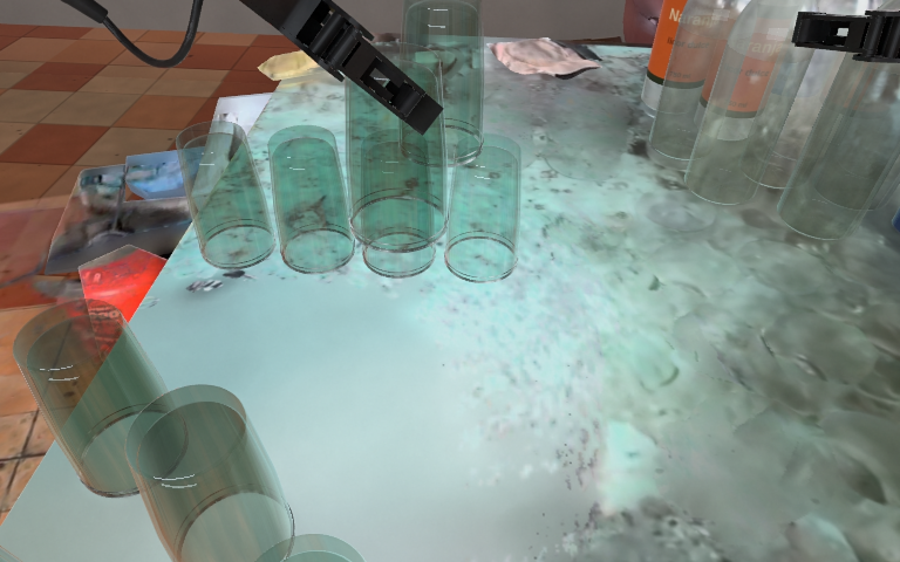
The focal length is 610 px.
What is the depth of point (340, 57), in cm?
27.3
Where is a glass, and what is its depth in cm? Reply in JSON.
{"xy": [70, 385], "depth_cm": 30.6}
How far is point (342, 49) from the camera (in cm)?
27.1
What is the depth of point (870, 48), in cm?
32.9
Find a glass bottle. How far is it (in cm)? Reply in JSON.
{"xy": [759, 101], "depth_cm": 53.7}
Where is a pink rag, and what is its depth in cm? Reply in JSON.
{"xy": [564, 67], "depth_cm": 83.5}
